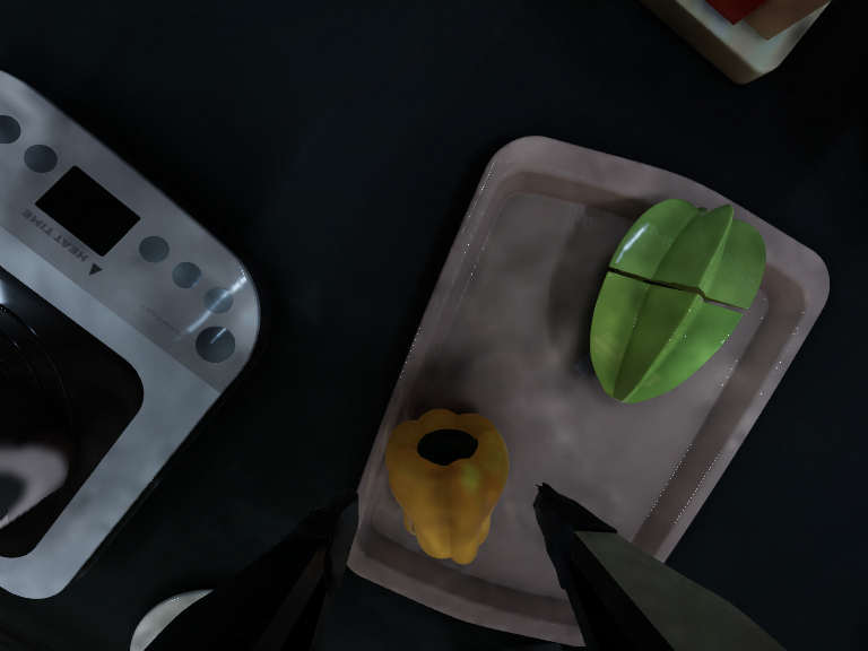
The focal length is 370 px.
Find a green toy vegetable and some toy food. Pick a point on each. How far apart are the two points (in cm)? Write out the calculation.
Green toy vegetable: pixel (641, 311), depth: about 13.4 cm
Toy food: pixel (439, 459), depth: about 14.3 cm
Offset across the image: about 9.3 cm
Depth offset = 14.3 - 13.4 = 0.9 cm
Distance = sqrt(offset across the image^2 + depth offset^2) = sqrt(9.3^2 + 0.9^2) = 9.3 cm
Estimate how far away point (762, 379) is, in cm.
15.8
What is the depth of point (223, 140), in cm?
15.3
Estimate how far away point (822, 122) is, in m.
0.147
